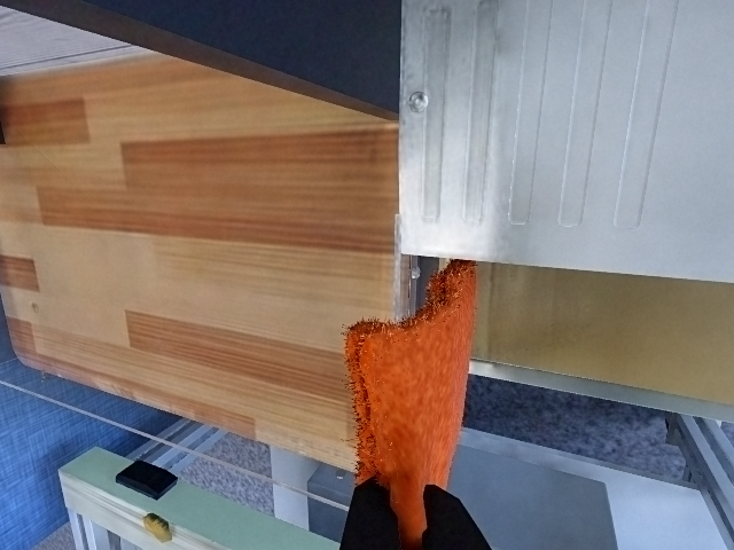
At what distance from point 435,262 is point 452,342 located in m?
0.132

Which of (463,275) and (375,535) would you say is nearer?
(375,535)

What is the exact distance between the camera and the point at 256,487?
1.083 meters

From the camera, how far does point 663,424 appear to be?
65.8cm

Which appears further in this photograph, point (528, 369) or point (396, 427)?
point (528, 369)

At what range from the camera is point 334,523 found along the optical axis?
1.677 feet

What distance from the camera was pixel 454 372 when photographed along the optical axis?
0.144 m

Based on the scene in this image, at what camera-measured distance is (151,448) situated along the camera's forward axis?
1.601 feet

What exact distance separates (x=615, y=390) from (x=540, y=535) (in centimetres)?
29.0

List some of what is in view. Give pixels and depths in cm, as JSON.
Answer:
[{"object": "orange cloth", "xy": [424, 351], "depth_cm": 12.5}]

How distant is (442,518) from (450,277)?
84mm

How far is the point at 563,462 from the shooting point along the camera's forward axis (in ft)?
1.767

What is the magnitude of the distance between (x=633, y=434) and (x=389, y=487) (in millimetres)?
742

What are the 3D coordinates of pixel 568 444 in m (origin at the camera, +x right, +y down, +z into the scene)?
(0.356, 0.302, 0.724)

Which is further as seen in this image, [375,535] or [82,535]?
[82,535]

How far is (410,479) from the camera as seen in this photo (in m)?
0.109

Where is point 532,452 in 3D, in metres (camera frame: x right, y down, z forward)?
(0.224, 0.242, 0.552)

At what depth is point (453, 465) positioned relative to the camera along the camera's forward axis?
547mm
